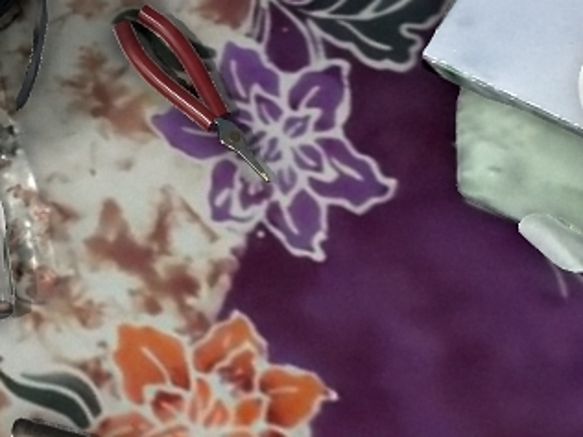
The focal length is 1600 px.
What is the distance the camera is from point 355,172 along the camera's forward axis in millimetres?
744

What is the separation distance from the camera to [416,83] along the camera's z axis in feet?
2.50

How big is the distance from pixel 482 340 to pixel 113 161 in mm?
186

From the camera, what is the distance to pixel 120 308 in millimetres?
714

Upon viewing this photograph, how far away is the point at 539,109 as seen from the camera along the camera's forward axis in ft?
2.42

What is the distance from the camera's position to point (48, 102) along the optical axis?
0.75 m

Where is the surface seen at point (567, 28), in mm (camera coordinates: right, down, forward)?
(128, -89, 751)

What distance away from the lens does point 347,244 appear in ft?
2.40

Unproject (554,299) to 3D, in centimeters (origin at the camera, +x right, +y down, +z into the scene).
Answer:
(11.7, 3.6, 72.7)

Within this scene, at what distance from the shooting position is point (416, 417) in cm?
70.5

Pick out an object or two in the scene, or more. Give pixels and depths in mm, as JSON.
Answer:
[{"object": "red pliers", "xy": [218, 113], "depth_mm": 739}, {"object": "pale green cloth", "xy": [576, 198], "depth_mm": 732}]

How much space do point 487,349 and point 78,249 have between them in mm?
188

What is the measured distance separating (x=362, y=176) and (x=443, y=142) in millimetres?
42

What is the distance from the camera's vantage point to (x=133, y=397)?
0.70 m

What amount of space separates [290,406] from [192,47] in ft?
0.58
